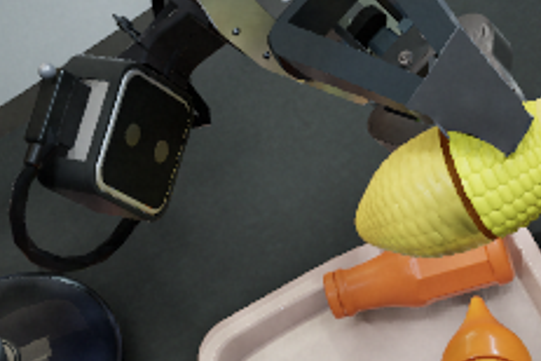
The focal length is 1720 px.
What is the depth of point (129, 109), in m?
0.570
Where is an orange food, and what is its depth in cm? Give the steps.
Location: (497, 338)
Edge pixels: (447, 344), (524, 344)
Span in pixels = 524 − 447 = 77 px
True span ≈ 2.9 cm
Distance from the camera = focal length × true span / span in pixels = 1720 × 2.9 / 77 = 64.8 cm
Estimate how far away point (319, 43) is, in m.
0.507
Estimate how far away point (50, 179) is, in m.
0.568
